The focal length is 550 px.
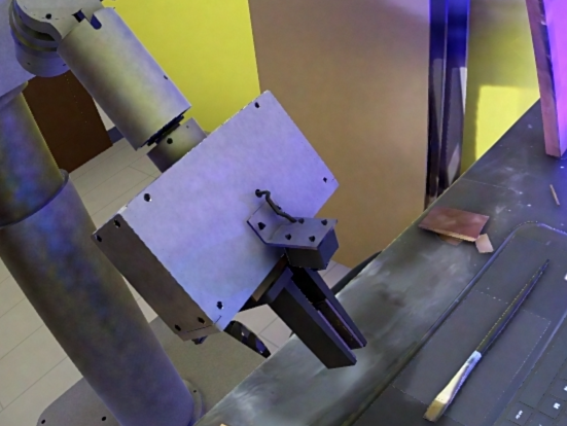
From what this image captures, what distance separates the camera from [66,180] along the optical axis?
2.503 ft

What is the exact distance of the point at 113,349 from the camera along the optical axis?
0.85m

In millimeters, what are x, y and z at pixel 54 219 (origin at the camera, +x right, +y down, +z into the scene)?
(-323, 4, 727)

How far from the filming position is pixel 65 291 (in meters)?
0.77

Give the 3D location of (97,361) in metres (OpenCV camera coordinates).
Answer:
(-0.311, 0.241, 0.849)

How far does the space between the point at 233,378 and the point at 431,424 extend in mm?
791

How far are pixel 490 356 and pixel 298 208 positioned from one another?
0.659 ft

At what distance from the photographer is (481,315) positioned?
1.446ft

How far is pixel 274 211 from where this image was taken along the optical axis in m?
0.33

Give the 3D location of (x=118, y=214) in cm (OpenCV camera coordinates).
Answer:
(-8.2, 0.0, 26.6)

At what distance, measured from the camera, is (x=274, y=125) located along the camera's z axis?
357mm

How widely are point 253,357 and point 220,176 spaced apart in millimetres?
888

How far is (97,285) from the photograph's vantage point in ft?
2.64

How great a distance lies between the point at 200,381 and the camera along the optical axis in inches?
44.06

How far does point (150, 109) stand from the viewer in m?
0.30
